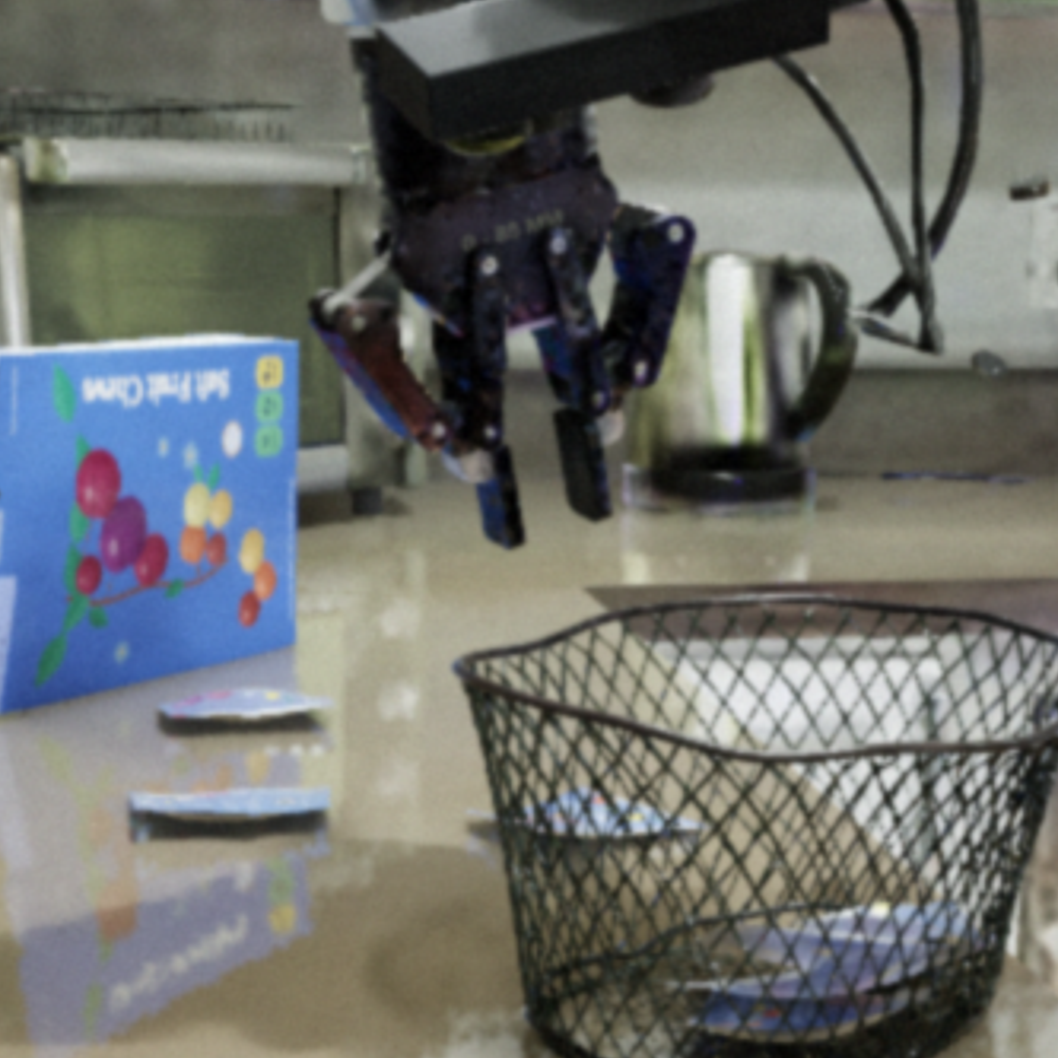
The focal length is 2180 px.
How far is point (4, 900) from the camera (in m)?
0.76
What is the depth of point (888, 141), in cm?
205.1
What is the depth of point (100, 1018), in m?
0.64
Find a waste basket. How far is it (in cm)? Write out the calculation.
Pixel: (487, 687)
Opposite edges: (505, 865), (1041, 824)
Apparent size = √((1041 − 505)² + (865 − 824)²) = 538 px
Real size ≈ 14.7 cm
Depth = focal length × real size ÷ apparent size = 2180 × 14.7 ÷ 538 = 59.6 cm
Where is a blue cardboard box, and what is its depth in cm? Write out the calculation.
Pixel: (14, 589)
Opposite edges: (90, 343), (90, 695)
Apparent size = 695 − 343 = 352 px
Real size ≈ 17.2 cm
Depth = focal length × real size ÷ apparent size = 2180 × 17.2 ÷ 352 = 106.5 cm
